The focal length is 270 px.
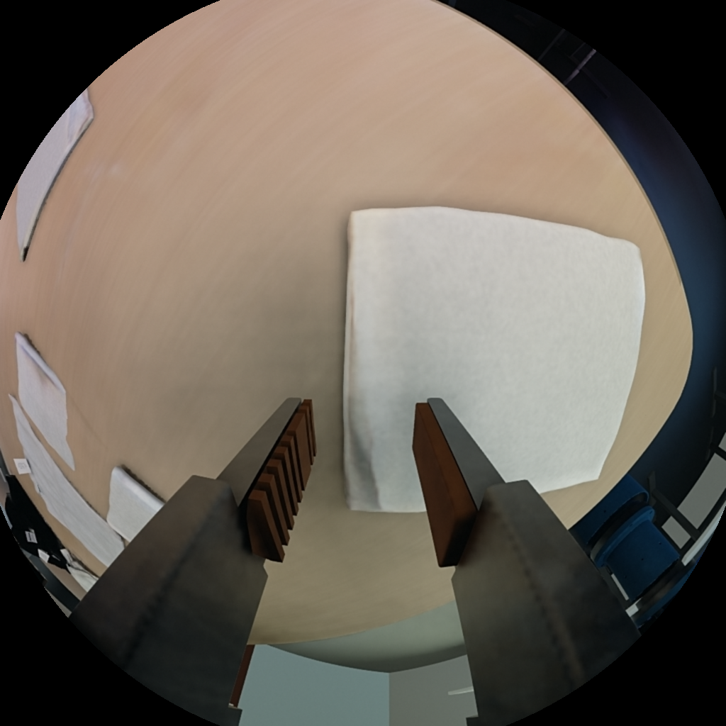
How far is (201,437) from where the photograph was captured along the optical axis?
0.426ft

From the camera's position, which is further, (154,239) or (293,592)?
(293,592)

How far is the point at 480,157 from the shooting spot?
0.288 ft

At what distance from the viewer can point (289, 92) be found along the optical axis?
0.262ft

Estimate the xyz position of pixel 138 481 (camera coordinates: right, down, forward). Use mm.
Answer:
(-180, 95, 148)

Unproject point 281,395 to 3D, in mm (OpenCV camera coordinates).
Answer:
(-38, 15, 120)

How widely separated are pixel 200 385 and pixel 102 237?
12.4 centimetres

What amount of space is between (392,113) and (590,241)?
0.349 feet

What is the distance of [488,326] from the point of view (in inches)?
3.83

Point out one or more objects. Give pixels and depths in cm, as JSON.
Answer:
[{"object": "white towel", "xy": [113, 534], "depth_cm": 18.1}]

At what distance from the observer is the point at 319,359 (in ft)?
0.378

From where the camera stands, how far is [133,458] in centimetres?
14.1

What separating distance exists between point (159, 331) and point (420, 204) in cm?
14.2

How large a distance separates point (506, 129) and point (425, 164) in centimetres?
5.2

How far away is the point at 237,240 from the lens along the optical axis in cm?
10.2

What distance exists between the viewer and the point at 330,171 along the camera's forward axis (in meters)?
0.093

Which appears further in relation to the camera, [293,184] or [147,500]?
[147,500]

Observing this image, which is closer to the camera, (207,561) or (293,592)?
(207,561)
